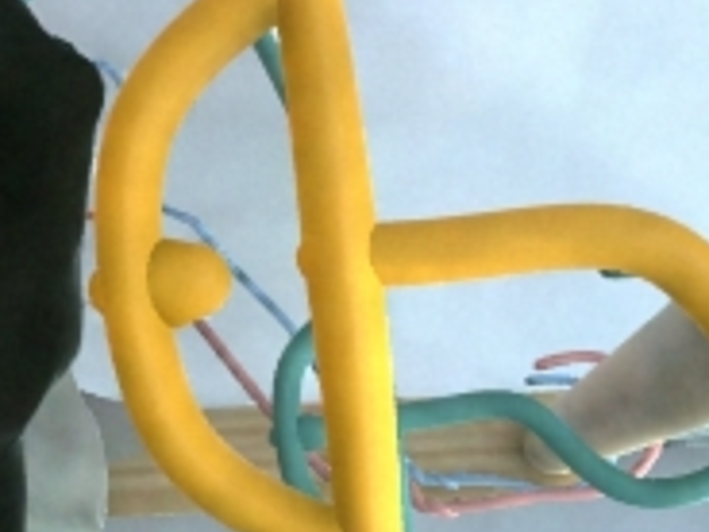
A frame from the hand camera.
For this photo, is pixel (x=263, y=360) or pixel (x=136, y=387) closer to the camera?
pixel (x=136, y=387)
How far is pixel (x=290, y=506) located from pixel (x=533, y=229)?
0.036 meters
Which is closer: pixel (x=298, y=422), pixel (x=290, y=40)?
pixel (x=290, y=40)
Depth to pixel (x=533, y=229), please.
0.098 meters
Let me know the depth of pixel (x=290, y=506).
0.099 meters
Depth of pixel (x=140, y=372) from the viewer?
0.098 meters
What is the direct line distance between pixel (x=263, y=360) and pixel (x=140, y=372)?
0.631 meters
